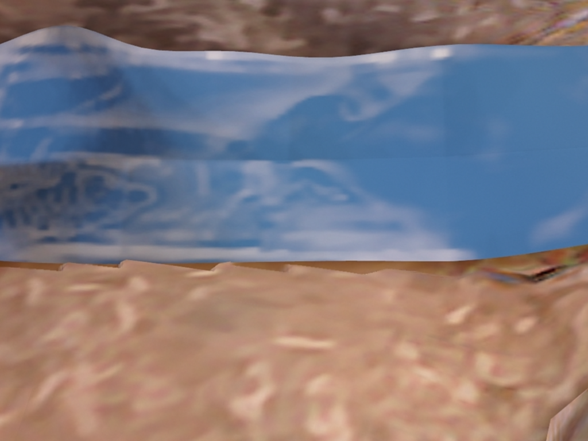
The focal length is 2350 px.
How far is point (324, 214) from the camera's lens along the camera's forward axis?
0.591 m

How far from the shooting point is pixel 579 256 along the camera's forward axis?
576 millimetres

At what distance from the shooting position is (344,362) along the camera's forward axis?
540 millimetres

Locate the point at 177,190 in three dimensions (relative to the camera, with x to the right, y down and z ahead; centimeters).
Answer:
(-3.0, -0.8, 60.1)

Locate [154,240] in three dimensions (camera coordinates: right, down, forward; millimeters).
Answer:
(-35, 5, 584)

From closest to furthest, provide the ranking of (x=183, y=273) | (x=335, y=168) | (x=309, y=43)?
(x=183, y=273) → (x=335, y=168) → (x=309, y=43)

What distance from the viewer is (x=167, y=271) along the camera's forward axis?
0.568 meters

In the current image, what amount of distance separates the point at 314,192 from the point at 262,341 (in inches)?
2.61

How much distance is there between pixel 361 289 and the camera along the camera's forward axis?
56.4 centimetres

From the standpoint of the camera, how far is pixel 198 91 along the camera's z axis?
63.1 centimetres

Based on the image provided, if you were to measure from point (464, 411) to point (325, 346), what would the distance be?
36 mm

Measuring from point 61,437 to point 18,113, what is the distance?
125 mm

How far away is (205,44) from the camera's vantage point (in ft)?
2.164

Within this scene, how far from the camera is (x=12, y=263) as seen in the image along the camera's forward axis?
58.1 centimetres

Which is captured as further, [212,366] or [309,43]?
[309,43]

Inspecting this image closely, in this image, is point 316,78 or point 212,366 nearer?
point 212,366

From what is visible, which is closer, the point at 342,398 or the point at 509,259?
the point at 342,398

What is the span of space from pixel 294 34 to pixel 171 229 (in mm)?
97

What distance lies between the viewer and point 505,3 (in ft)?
2.191

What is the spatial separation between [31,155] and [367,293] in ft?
0.349

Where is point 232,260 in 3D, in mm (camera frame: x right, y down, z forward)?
(-15, 10, 576)

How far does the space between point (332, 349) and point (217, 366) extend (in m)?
0.027

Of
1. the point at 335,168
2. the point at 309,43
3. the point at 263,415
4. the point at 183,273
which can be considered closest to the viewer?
the point at 263,415
